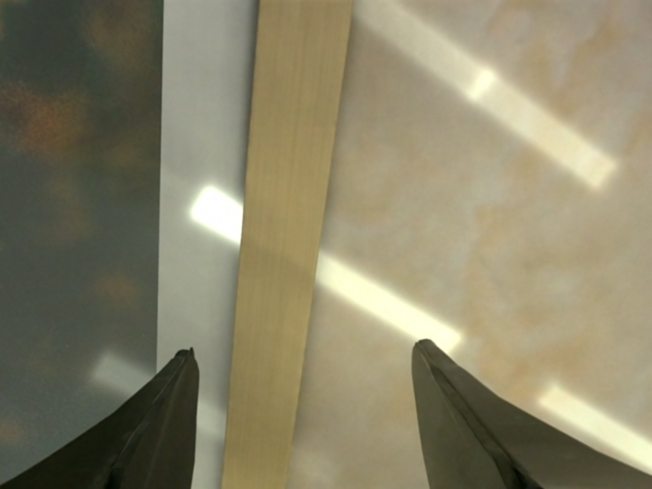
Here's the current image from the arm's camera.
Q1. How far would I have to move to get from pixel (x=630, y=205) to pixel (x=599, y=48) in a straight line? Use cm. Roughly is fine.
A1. 5 cm.

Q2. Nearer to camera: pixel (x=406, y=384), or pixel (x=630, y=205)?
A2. Pixel (x=630, y=205).

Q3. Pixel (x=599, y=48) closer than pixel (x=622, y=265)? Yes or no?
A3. Yes.

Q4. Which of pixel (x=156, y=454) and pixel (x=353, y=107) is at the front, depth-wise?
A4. Pixel (x=156, y=454).

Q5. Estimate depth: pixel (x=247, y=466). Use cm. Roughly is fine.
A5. 22 cm.

